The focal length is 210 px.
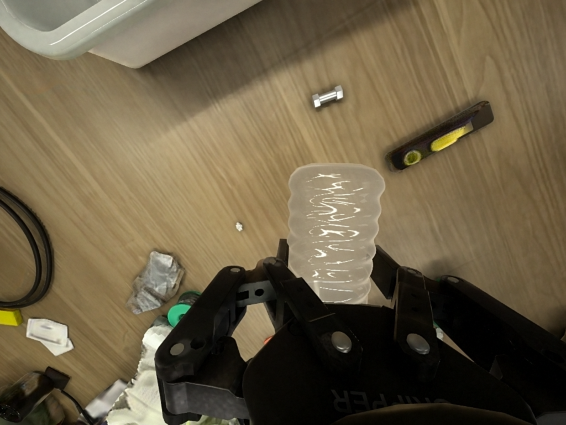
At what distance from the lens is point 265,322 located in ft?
1.045

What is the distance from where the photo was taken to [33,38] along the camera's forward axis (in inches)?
5.42

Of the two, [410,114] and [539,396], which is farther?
[410,114]

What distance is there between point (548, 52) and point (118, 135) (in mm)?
472

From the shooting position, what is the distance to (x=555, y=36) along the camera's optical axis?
20.3 cm

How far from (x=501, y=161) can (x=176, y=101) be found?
38.0 cm

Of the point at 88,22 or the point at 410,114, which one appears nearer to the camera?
the point at 88,22

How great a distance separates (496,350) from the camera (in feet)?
0.276

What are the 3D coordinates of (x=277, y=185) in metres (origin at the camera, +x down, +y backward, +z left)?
(-0.034, -0.257, 0.007)

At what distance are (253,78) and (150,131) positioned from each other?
13.8 centimetres

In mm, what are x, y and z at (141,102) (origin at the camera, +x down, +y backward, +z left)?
(-126, -237, 162)

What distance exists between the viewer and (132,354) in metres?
0.350

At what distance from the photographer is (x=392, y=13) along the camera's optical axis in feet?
0.669

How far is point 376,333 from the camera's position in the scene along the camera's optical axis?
7.7cm

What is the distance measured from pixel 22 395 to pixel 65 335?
0.119 metres

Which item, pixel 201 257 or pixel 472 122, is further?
pixel 201 257

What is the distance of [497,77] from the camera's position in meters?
0.215
